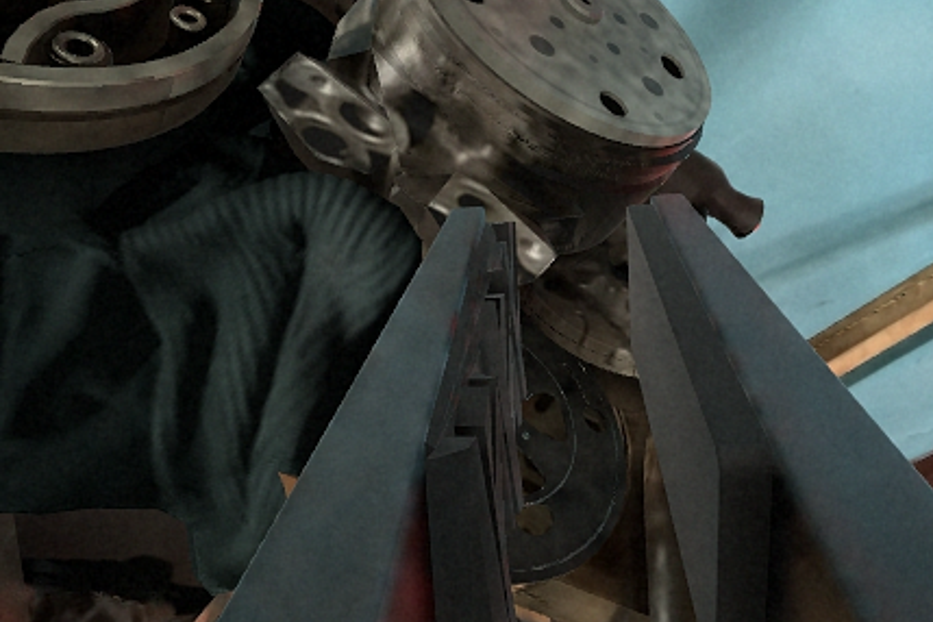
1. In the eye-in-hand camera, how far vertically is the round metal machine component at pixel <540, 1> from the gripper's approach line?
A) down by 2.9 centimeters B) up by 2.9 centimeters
B
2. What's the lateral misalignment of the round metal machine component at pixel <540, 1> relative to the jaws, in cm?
Left by 0.4 centimeters
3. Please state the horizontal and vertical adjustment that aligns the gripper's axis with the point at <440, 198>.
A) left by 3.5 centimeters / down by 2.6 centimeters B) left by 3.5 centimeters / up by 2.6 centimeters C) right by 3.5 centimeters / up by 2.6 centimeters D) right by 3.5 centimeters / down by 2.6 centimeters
A
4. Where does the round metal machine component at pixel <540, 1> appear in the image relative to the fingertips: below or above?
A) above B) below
A
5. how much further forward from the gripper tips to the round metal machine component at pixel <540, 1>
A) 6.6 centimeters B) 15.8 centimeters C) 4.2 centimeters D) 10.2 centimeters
B
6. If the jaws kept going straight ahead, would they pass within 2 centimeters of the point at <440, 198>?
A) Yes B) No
B
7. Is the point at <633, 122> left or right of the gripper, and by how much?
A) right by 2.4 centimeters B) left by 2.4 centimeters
A
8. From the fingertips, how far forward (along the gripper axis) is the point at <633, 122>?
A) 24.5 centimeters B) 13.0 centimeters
B
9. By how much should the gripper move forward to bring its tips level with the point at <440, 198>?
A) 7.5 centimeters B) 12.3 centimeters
B
